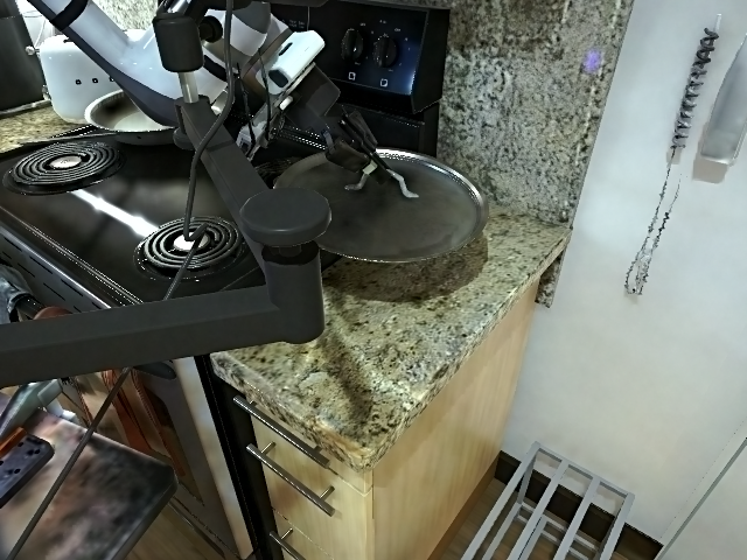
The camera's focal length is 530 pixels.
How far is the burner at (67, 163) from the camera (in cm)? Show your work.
Real span: about 19.8 cm
Edge pixels: (14, 165), (116, 162)
Span in the image = sqrt((116 - 14)^2 + (165 - 162)^2) = 102 px
Distance from the camera = focal length * real span / span in the image = 530 * 19.8 / 102 = 102.9 cm
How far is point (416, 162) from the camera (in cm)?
88.6
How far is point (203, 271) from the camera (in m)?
0.837
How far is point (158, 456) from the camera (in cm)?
108.9
